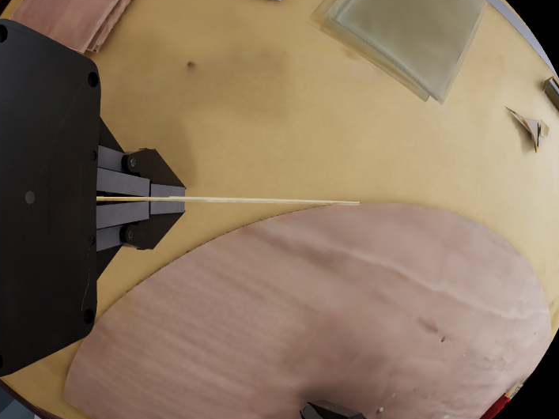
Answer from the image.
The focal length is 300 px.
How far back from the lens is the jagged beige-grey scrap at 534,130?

Roughly 244mm.

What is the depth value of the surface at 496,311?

Estimated at 250mm.

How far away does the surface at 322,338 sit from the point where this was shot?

I'd say 228mm.

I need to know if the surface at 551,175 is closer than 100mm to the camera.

no

